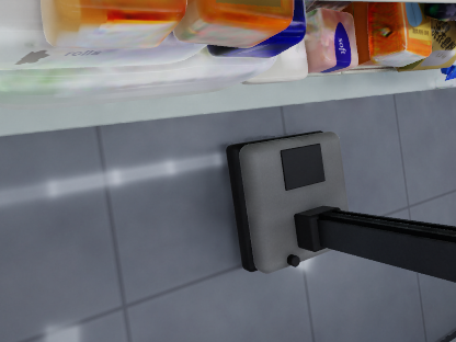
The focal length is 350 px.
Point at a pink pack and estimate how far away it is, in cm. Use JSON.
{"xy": [339, 49], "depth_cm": 86.5}
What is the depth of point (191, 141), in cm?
134.1
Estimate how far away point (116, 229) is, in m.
1.198
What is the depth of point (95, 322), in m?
1.154
